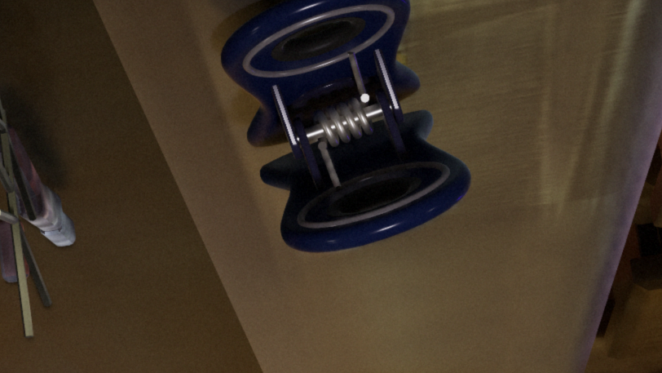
### Ranking the spot at (156, 364) and the clamp located at (406, 173) by distance from the camera, which comes out farther?
The spot at (156, 364).

### how much deeper in the frame is the spot at (313, 276) than the spot at (333, 15)
Give it in cm.
Around 26.4 cm.

### Next, the distance between the spot at (333, 15) and the clamp located at (406, 173). Give it in cm.
Around 3.4 cm.

### Which is the closer of the two, the spot at (558, 120) or the spot at (260, 127)?
The spot at (260, 127).

### Next: the spot at (219, 213) or the spot at (452, 365), which is closer to the camera?
The spot at (219, 213).

